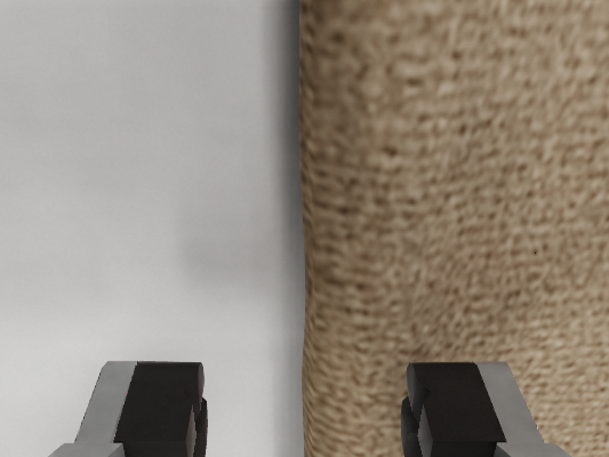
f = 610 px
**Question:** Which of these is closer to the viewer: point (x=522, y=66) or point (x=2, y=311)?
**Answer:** Looks like point (x=522, y=66).

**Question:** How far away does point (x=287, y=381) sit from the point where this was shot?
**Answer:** About 0.127 m from the camera.

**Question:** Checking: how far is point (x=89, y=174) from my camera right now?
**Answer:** Its depth is about 0.100 m.

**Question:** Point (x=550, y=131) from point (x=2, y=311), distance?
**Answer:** The distance is about 0.100 m.

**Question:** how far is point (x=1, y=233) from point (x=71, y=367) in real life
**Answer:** I get 0.032 m.

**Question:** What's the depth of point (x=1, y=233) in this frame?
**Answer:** Its depth is about 0.104 m.

